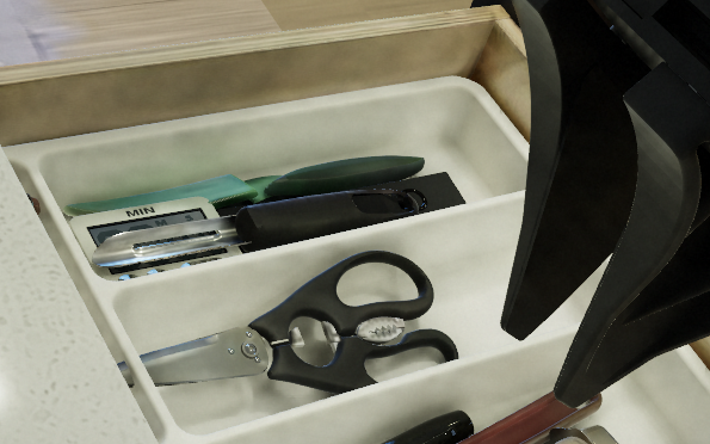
<question>In three-dimensional space, how far apart are the spot at pixel 136,398 and the black handled scissors at 171,369, in millimetres?</question>
<answer>21</answer>
<question>From the camera's point of view, which is nearer: the black handled scissors at 171,369 or the green knife at 211,191?</question>
<answer>black handled scissors</answer>
<question>Can you estimate how far the black handled utensil at 272,217 is from the green knife at 211,191, in millimetres?</question>
<answer>45</answer>
<question>Please report the distance between the lens and the spot at pixel 561,61. Give it in millimetres.</question>
<answer>349</answer>
<question>At what distance from the camera does the spot at pixel 393,281 appear, in millimetres?</question>
<answer>770</answer>
